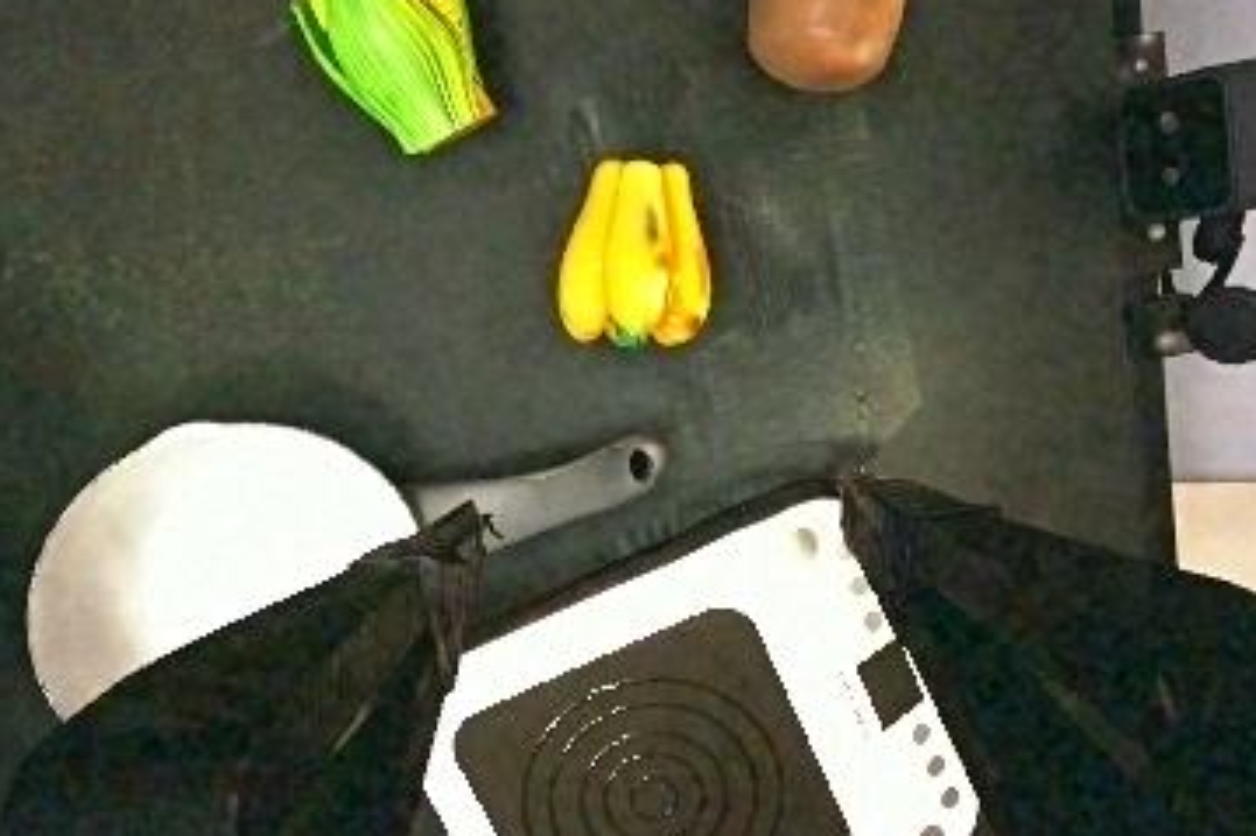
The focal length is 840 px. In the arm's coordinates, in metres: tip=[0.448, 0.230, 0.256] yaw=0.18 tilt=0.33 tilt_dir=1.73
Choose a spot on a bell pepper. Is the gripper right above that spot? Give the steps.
Bell pepper: at (634, 229)
Spot straight below the gripper: (634, 372)
Error right in the picture ≈ 0.002 m
Error up in the picture ≈ 0.049 m
Picture right, in the arm's axes = (cos(yaw), sin(yaw)) = (cos(0.18), sin(0.18)) = (0.984, 0.179)
Picture up, in the arm's axes = (-sin(yaw), cos(yaw)) = (-0.179, 0.984)
Move = error right * picture right + error up * picture up = 0.002 * (0.984, 0.179) + 0.049 * (-0.179, 0.984) = (-0.007, 0.049) m
Target = tip + move = (0.448, 0.230) + (-0.007, 0.049) = (0.441, 0.279) m
Distance to move = sqrt((-0.007)^2 + 0.049^2) = 0.049 m
Lined up (within 0.02 m)? 0.049 >= 0.02, so no
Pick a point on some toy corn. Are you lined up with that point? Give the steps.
Toy corn: at (418, 43)
Spot straight below the gripper: (634, 372)
Error right in the picture ≈ -0.057 m
Error up in the picture ≈ 0.106 m
Picture right, in the arm's axes = (cos(yaw), sin(yaw)) = (cos(0.18), sin(0.18)) = (0.984, 0.179)
Picture up, in the arm's axes = (-sin(yaw), cos(yaw)) = (-0.179, 0.984)
Move = error right * picture right + error up * picture up = -0.057 * (0.984, 0.179) + 0.106 * (-0.179, 0.984) = (-0.075, 0.094) m
Target = tip + move = (0.448, 0.230) + (-0.075, 0.094) = (0.373, 0.324) m
Distance to move = sqrt((-0.075)^2 + 0.094^2) = 0.120 m
Lined up (within 0.02 m)? 0.120 >= 0.02, so no
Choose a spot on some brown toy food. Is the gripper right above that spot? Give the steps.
Brown toy food: at (813, 40)
Spot straight below the gripper: (634, 372)
Error right in the picture ≈ 0.057 m
Error up in the picture ≈ 0.101 m
Picture right, in the arm's axes = (cos(yaw), sin(yaw)) = (cos(0.18), sin(0.18)) = (0.984, 0.179)
Picture up, in the arm's axes = (-sin(yaw), cos(yaw)) = (-0.179, 0.984)
Move = error right * picture right + error up * picture up = 0.057 * (0.984, 0.179) + 0.101 * (-0.179, 0.984) = (0.038, 0.110) m
Target = tip + move = (0.448, 0.230) + (0.038, 0.110) = (0.486, 0.340) m
Distance to move = sqrt(0.038^2 + 0.110^2) = 0.116 m
Lined up (within 0.02 m)? 0.116 >= 0.02, so no
